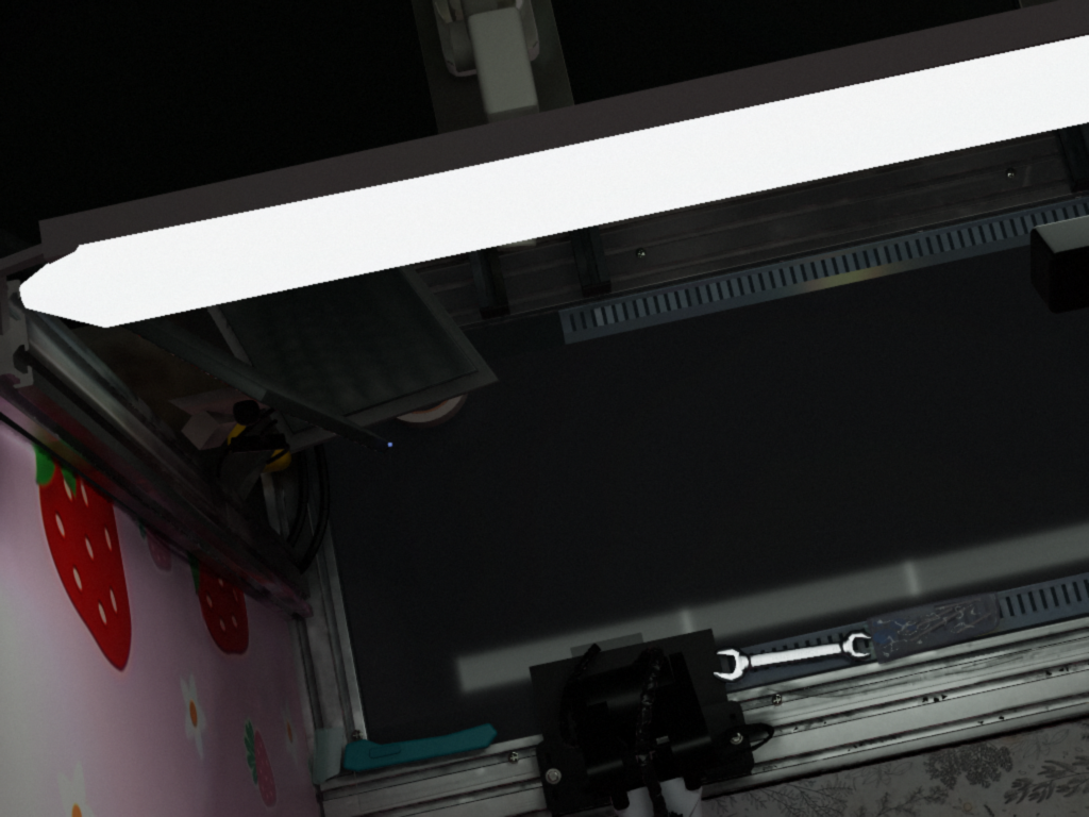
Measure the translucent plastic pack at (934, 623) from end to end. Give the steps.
Physical span ≈ 12.7 cm
Endpoints: (872, 641), (999, 606)
Span in the image = √((999 - 872)² + (641 - 606)²) = 132 px
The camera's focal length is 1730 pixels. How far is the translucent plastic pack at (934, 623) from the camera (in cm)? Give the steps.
Distance = focal length · physical span / span in the image = 1730 · 12.7 / 132 = 166.4 cm
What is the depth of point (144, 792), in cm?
109.6
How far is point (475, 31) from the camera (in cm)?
156.6
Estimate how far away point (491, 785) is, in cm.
165.7
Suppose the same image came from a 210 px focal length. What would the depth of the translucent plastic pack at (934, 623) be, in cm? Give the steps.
Distance = focal length · physical span / span in the image = 210 · 12.7 / 132 = 20.2 cm
